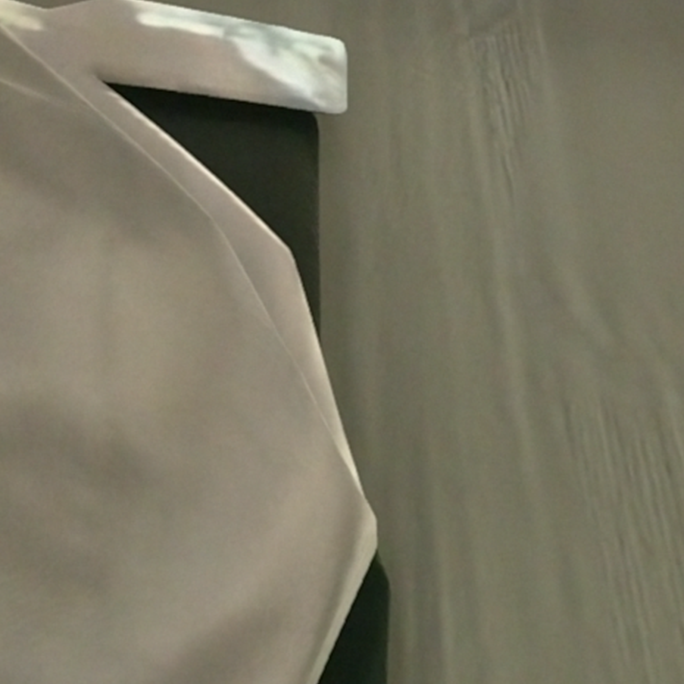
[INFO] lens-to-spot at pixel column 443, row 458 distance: 22 cm.
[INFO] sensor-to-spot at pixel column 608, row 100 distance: 31 cm.
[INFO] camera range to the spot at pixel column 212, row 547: 14 cm.
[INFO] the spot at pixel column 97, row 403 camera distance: 15 cm.
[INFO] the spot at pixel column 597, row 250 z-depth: 27 cm.
